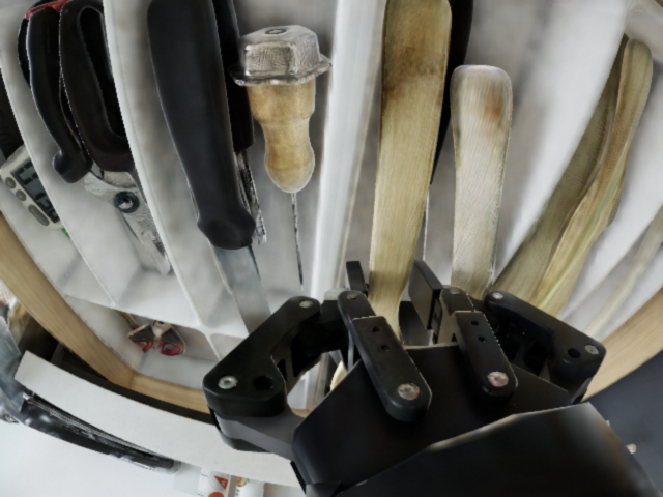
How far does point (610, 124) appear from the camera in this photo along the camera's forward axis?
0.108 metres

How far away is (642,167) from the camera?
0.376 feet

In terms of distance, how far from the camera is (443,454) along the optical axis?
0.036 meters

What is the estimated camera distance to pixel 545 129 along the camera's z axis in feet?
0.363

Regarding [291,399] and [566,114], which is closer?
[566,114]

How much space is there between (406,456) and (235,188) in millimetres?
129

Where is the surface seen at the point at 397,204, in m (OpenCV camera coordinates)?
(0.028, -0.019, 0.130)

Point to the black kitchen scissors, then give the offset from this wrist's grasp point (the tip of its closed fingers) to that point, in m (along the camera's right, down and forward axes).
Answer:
[74, 58], offset (-0.152, -0.106, -0.078)

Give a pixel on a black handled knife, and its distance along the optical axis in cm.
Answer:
(199, 66), 9.7 cm

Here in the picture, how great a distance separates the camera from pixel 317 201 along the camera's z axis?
188 mm

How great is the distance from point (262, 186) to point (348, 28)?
0.120 metres

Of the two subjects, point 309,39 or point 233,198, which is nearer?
point 309,39

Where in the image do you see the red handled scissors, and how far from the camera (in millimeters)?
[164,332], 347 millimeters

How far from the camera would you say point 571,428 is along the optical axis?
31 mm

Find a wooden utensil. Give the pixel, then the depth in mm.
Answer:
[401,118], 108 mm

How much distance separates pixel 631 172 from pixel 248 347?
0.230 metres

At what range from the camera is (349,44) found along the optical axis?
0.084m

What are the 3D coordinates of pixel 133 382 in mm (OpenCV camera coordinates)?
(-316, 214, 390)

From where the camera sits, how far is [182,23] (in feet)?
0.280

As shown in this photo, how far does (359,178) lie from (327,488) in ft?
0.506

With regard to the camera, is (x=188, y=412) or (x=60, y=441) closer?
(x=188, y=412)
